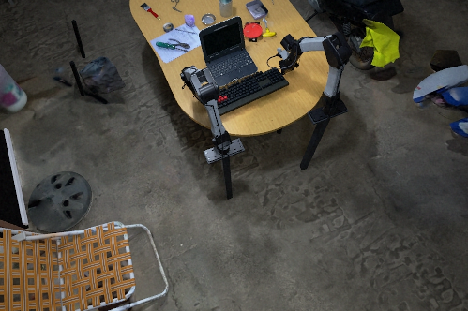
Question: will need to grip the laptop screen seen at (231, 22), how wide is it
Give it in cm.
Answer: 26

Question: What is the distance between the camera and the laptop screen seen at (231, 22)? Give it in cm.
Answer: 181

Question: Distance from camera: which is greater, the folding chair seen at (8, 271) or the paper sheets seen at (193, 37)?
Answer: paper sheets

